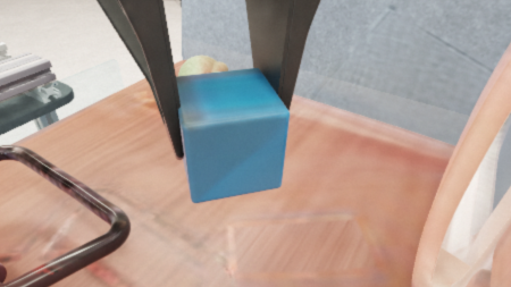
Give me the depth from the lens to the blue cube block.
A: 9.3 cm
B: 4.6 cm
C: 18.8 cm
A
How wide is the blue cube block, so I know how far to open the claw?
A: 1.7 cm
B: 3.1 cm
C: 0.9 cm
B
